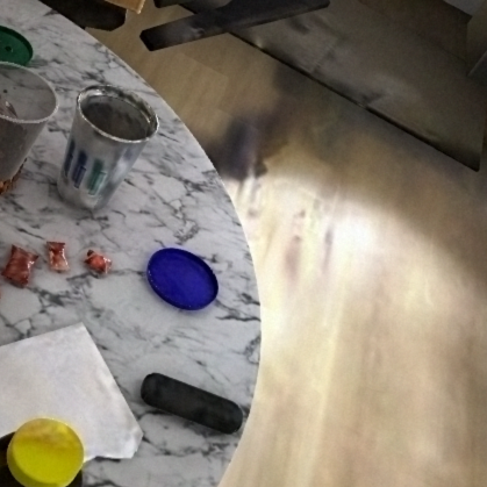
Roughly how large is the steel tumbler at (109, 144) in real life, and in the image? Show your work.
Physical size ≈ 14.3 cm
Edges: (94, 210), (123, 88)
Apparent size = sqrt((123 - 94)^2 + (210 - 88)^2) = 125 px
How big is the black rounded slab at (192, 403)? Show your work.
Physical size ≈ 11.0 cm
Edges: (142, 384), (242, 422)
Apparent size = sqrt((242 - 142)^2 + (422 - 384)^2) = 107 px
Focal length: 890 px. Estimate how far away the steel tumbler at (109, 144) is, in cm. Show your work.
Distance = focal length * physical size / apparent size = 890 * 14.3 / 125 = 101.8 cm
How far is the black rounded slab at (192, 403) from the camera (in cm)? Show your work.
Distance = focal length * physical size / apparent size = 890 * 11.0 / 107 = 91.5 cm
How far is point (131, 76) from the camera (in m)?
1.267
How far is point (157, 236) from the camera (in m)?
1.064
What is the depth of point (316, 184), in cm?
261.5
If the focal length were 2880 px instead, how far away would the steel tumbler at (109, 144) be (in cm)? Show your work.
Distance = focal length * physical size / apparent size = 2880 * 14.3 / 125 = 329.5 cm
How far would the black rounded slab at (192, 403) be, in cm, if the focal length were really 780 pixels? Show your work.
Distance = focal length * physical size / apparent size = 780 * 11.0 / 107 = 80.2 cm
